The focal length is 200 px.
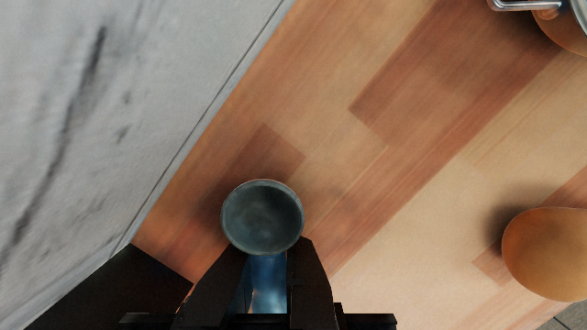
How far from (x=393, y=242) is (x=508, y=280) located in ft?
0.264

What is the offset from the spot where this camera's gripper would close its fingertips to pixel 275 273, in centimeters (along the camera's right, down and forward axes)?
(0.3, 0.0, -1.9)

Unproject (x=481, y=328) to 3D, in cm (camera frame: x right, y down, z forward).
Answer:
(12.6, 11.0, 13.7)

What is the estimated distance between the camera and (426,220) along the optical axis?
0.116m

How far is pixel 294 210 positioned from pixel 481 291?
0.138 meters

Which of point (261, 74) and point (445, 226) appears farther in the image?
point (445, 226)

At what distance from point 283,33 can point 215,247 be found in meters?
0.119

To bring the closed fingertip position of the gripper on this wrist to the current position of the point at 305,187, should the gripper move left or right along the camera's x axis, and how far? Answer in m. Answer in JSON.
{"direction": "right", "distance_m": 0.018}

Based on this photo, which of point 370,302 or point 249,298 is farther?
point 370,302

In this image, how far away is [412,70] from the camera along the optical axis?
0.316 ft

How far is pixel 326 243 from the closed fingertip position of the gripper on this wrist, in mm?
32

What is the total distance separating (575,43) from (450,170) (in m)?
0.062

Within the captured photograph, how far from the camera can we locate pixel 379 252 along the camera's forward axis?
122mm

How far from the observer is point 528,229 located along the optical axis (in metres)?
0.099

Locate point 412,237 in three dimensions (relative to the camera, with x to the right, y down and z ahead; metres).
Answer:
(0.069, 0.043, 0.119)

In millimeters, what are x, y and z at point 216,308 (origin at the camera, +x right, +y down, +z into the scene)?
(-25, 47, 67)

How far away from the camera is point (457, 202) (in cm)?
11.4

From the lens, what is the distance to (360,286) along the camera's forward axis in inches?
5.04

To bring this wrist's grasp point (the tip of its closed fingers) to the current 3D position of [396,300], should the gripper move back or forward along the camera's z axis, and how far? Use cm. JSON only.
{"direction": "forward", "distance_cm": 1.9}

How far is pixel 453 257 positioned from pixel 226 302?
13.1cm

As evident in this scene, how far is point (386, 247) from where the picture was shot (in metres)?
0.121

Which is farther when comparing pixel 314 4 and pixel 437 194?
pixel 437 194

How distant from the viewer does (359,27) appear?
92 millimetres

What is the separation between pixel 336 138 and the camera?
0.342 ft

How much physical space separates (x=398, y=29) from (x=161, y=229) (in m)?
0.159
